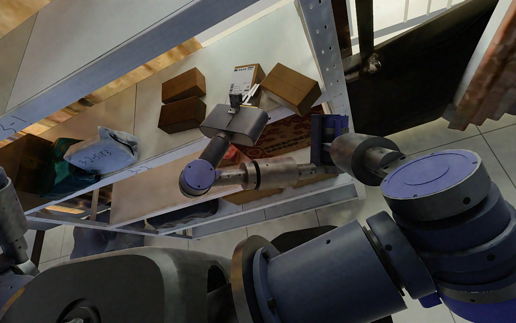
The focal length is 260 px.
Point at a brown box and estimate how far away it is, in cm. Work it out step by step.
Pixel: (169, 118)
Opposite edges: (158, 120), (205, 109)
Apparent size = sqrt((205 - 158)^2 + (120 - 109)^2) = 48 px
True size ≈ 16.0 cm
Depth = focal length * true size / apparent size = 260 * 16.0 / 48 = 86.7 cm
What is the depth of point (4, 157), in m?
1.00
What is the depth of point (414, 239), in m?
0.26
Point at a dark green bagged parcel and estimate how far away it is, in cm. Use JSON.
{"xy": [60, 177], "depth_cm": 90.4}
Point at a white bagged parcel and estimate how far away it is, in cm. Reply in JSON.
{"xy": [98, 156], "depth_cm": 85.5}
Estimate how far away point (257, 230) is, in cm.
211.5
